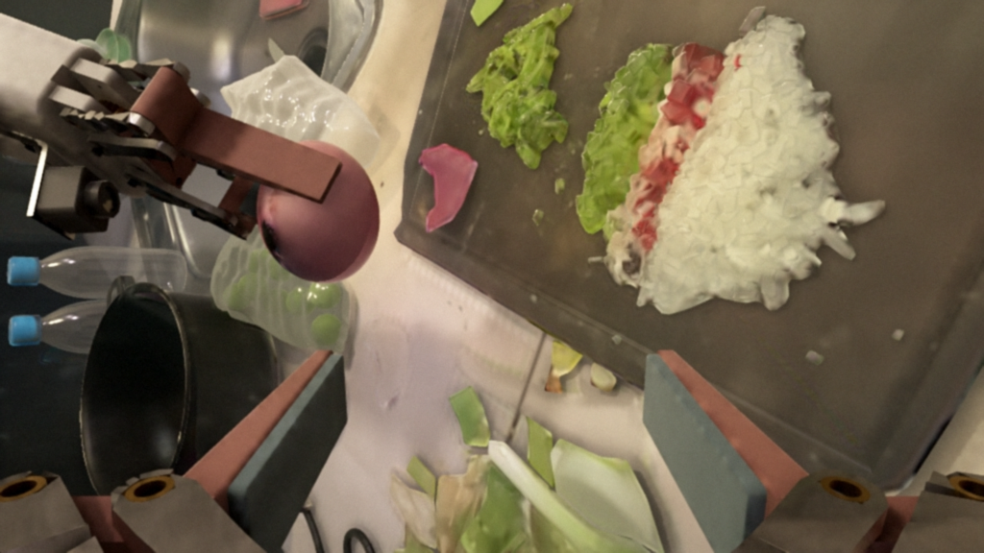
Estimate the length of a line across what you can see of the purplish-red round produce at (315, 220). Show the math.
Actual span ~ 5.7 cm
Edge pixels: (278, 262), (363, 167)
Span in pixels = sqrt((363 - 278)**2 + (262 - 167)**2) = 127 px
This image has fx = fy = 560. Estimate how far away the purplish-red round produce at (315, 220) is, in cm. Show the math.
Depth = focal length * actual span / span in pixels = 560 * 5.7 / 127 = 25.1 cm
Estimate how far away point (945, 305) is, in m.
0.19
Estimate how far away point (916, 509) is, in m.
0.07
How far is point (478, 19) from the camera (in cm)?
33.6
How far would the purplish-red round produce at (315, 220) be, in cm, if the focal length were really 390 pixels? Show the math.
Depth = focal length * actual span / span in pixels = 390 * 5.7 / 127 = 17.5 cm
